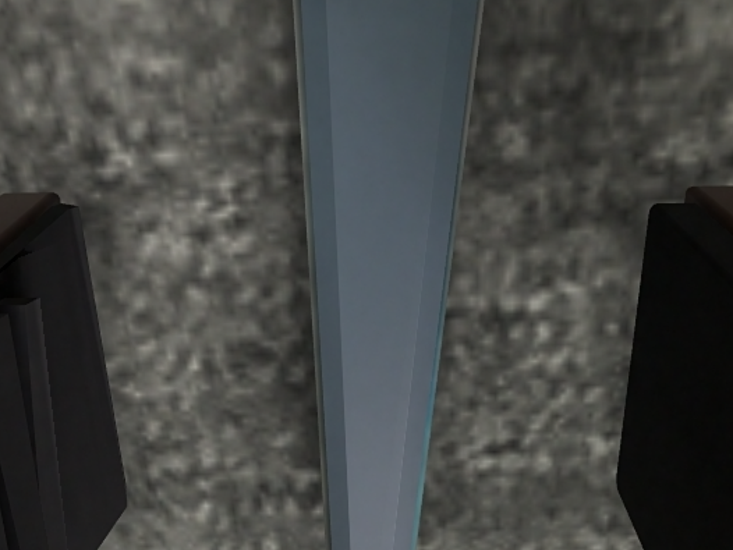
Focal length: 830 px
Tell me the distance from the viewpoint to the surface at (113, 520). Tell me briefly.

The surface at (113, 520) sits 6.7 cm from the camera.

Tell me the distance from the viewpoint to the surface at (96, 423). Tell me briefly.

The surface at (96, 423) sits 6.3 cm from the camera.

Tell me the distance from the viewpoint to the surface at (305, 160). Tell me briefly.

The surface at (305, 160) sits 5.2 cm from the camera.

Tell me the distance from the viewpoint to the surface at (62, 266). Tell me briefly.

The surface at (62, 266) sits 5.6 cm from the camera.

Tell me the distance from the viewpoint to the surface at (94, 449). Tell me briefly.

The surface at (94, 449) sits 6.2 cm from the camera.

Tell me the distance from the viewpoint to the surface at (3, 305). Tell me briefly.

The surface at (3, 305) sits 4.6 cm from the camera.

